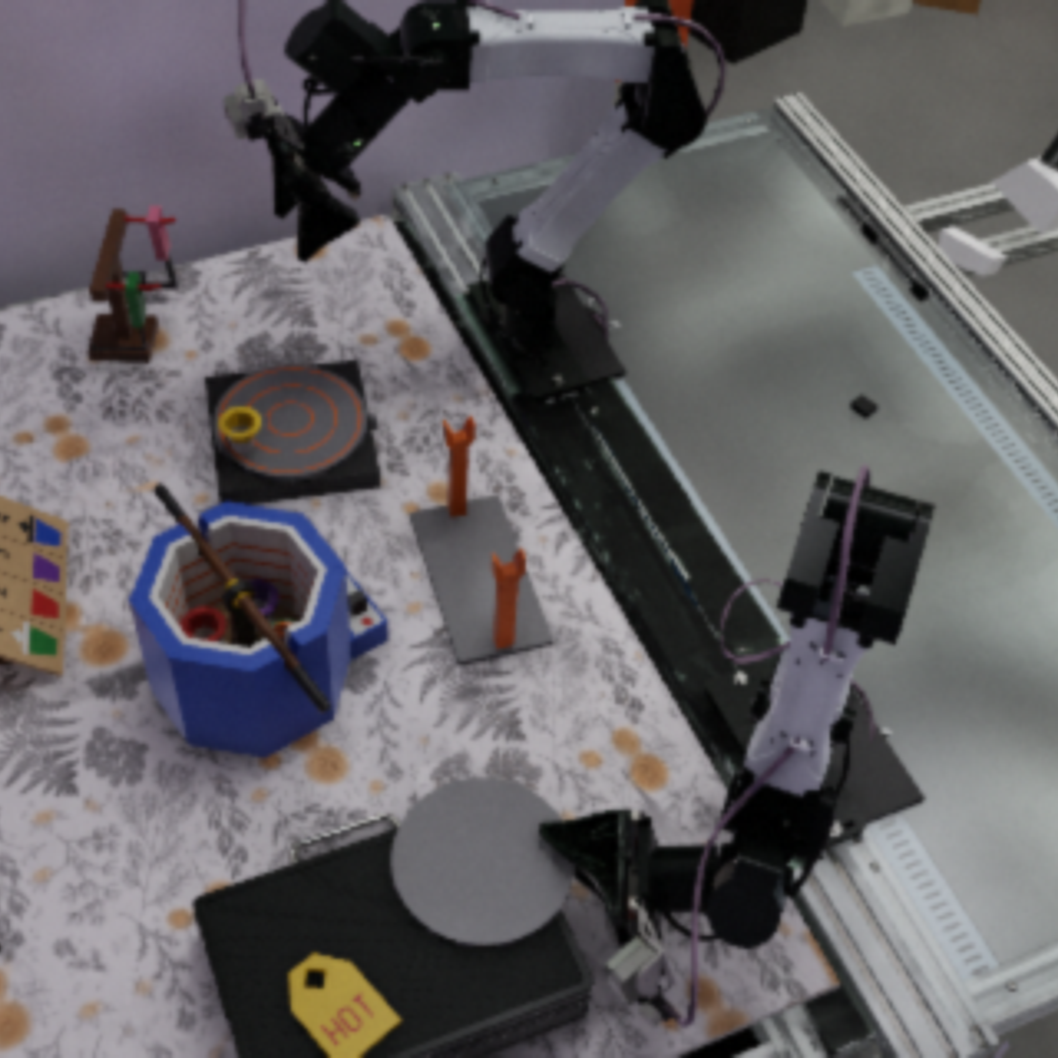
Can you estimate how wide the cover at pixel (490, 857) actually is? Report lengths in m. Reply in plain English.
Side to side, the width of the cover at pixel (490, 857) is about 0.14 metres.
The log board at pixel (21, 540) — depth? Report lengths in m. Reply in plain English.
Along the camera's viewing axis, the log board at pixel (21, 540) is 1.62 metres out.
